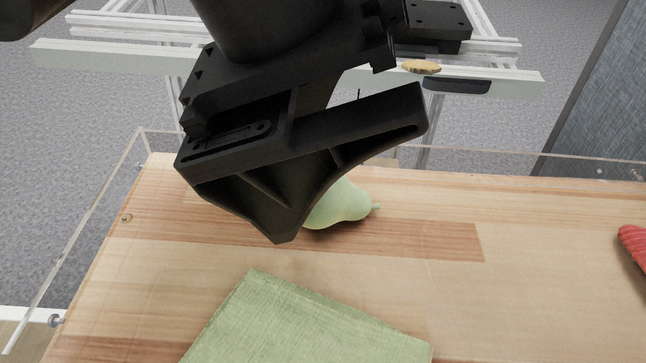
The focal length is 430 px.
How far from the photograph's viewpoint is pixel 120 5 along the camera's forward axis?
50.9 cm

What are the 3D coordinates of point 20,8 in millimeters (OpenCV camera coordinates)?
(-64, -36, 91)

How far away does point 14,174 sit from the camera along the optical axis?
113.7 cm

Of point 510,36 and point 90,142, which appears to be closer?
point 90,142

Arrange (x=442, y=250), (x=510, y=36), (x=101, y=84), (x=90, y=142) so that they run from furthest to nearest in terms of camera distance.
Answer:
1. (x=510, y=36)
2. (x=101, y=84)
3. (x=90, y=142)
4. (x=442, y=250)

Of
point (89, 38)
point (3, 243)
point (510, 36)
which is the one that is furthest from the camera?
point (510, 36)

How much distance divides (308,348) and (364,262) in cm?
6.5

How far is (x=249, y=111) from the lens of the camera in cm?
18.5

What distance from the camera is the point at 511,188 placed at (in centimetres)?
30.1

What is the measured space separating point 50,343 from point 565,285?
0.269 m

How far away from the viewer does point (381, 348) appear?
7.93 inches

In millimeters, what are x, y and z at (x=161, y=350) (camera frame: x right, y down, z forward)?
(-77, 80, 206)

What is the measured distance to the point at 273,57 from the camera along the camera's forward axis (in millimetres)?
166

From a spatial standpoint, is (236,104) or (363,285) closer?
(236,104)

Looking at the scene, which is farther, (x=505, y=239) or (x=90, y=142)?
(x=90, y=142)

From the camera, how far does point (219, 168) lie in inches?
6.69

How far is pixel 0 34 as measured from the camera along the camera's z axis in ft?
0.336

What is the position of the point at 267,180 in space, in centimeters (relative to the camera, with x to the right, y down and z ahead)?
(-2.5, 0.0, 19.4)

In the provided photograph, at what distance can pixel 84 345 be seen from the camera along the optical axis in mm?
206

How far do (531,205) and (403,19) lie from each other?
187mm

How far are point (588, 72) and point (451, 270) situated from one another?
40.6cm

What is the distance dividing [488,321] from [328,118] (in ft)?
0.463

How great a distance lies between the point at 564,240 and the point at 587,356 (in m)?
0.076
